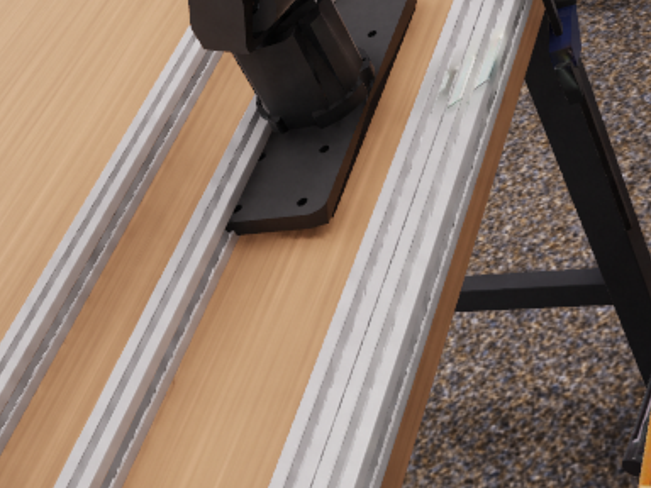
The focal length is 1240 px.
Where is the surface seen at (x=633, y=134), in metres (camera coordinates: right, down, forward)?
(0.356, -0.127, 1.402)

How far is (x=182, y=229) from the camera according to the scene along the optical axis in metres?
0.698

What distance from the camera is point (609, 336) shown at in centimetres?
121.0

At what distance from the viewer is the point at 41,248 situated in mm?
743

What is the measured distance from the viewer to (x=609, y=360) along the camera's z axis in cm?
118.9

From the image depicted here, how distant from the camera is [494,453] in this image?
1171 millimetres

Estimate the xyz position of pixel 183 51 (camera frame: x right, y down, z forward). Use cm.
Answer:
(-8.9, -12.3, 80.4)

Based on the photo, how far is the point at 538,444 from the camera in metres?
1.156

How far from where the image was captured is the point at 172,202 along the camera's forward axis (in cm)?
72.1

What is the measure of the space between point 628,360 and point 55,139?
0.613 m

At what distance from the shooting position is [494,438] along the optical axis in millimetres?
1184

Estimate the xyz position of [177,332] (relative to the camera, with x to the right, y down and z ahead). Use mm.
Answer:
(-72, 44, 626)

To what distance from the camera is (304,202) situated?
0.652m
